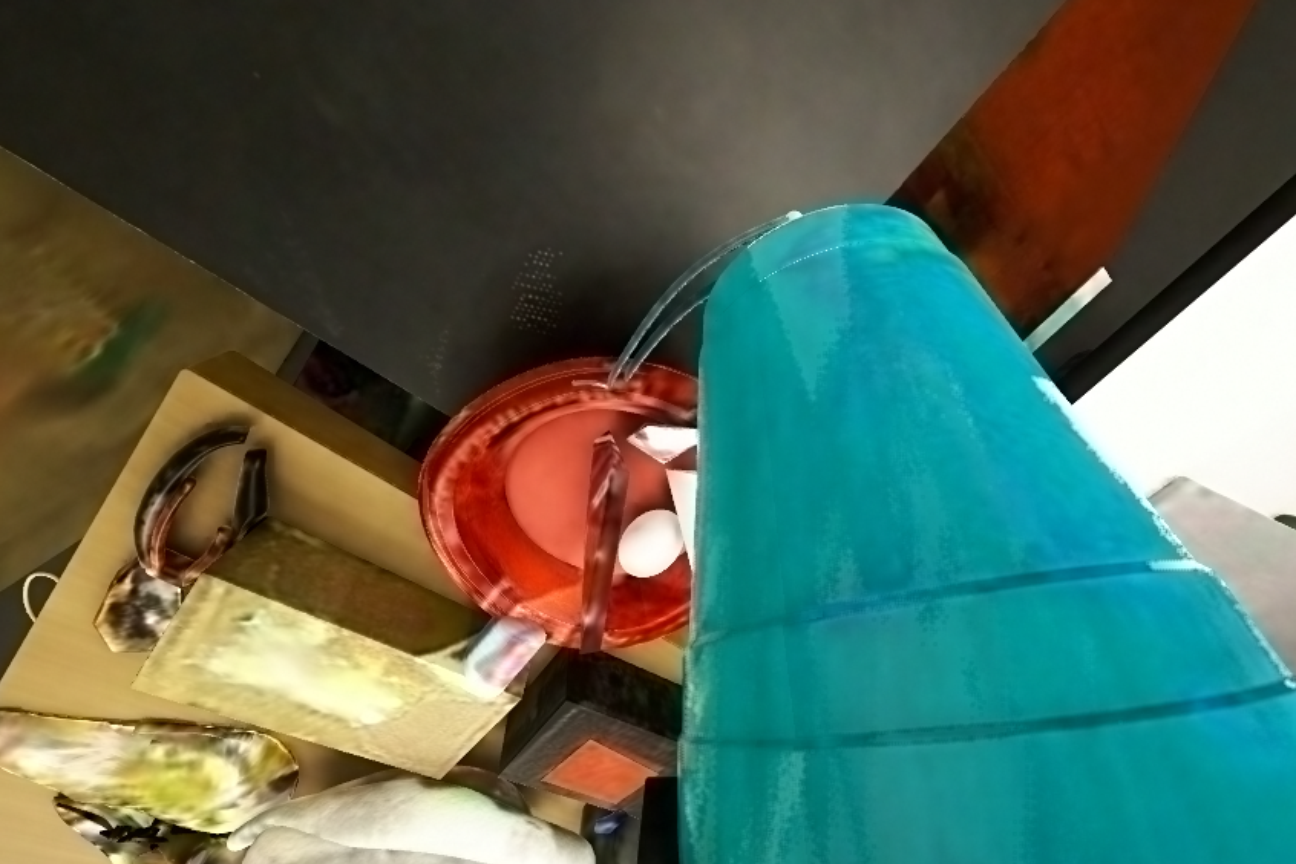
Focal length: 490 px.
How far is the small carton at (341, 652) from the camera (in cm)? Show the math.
Real size ≈ 10.0 cm
Edge pixels: (307, 739), (376, 565)
Apparent size = sqrt((376 - 307)^2 + (739 - 565)^2) = 187 px
Depth = focal length * real size / apparent size = 490 * 10.0 / 187 = 26.2 cm
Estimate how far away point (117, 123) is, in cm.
19.0
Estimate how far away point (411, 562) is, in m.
0.27
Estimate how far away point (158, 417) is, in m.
0.22
